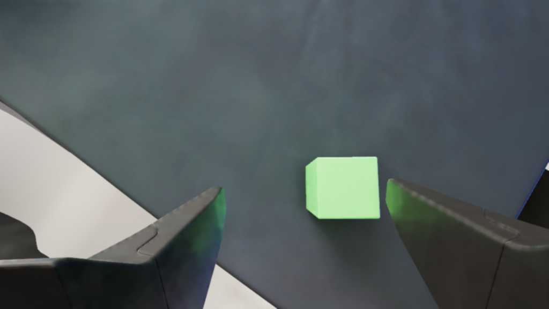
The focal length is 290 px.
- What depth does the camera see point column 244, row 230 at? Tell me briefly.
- Looks like 7.5 inches.
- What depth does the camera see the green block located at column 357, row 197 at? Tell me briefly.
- Looks like 5.2 inches.
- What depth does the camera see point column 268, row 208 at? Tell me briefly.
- Looks like 7.6 inches.
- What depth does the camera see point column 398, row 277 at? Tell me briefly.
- Looks like 7.3 inches.
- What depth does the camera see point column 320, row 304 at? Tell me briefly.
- Looks like 7.3 inches.
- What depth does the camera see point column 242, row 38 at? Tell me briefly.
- Looks like 8.1 inches.
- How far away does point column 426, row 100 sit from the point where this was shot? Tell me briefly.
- Roughly 7.8 inches from the viewpoint.
